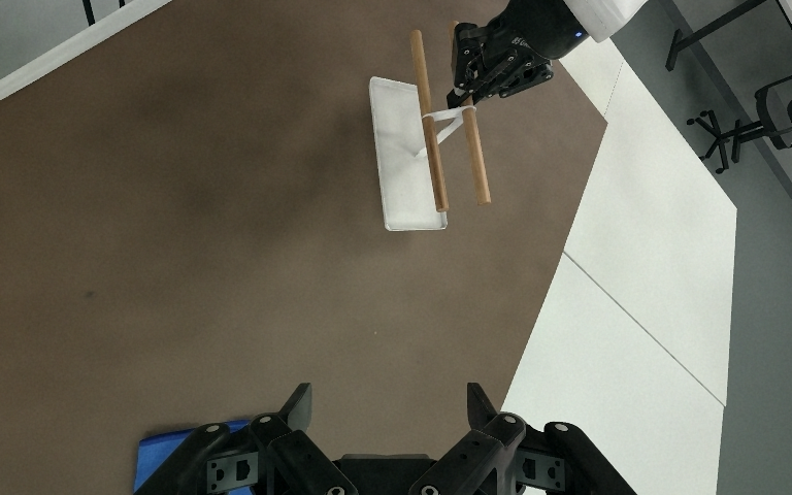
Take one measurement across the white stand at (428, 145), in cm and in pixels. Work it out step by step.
Physical span ≈ 27.0 cm
Edges: (414, 30), (439, 228)
Span in the image = √((439 − 414)² + (228 − 30)²) = 200 px
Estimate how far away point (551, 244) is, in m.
0.672
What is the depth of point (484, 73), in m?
0.320
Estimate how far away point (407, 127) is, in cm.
48.9
